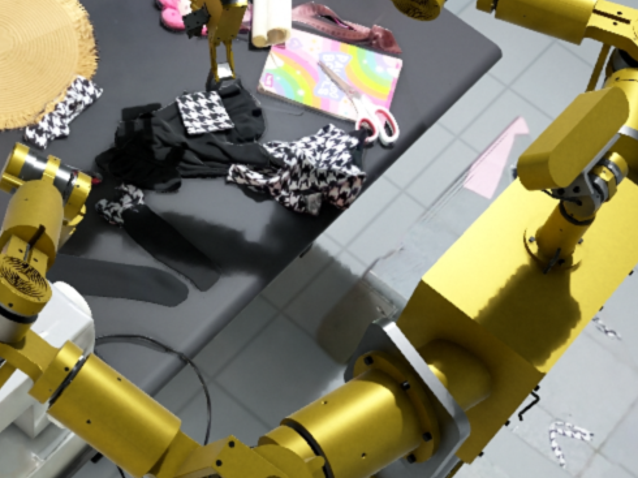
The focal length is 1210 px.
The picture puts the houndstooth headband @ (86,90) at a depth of 2.09 metres.
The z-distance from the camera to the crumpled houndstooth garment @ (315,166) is 2.07 metres.
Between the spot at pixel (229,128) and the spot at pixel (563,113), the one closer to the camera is the spot at pixel (563,113).
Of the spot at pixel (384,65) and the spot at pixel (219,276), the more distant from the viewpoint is the spot at pixel (384,65).
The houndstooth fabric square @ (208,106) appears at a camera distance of 2.12 metres.
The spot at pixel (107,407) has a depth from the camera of 1.27 metres.
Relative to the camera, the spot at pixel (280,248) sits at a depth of 2.00 metres.
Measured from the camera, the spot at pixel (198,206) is 2.01 metres away.
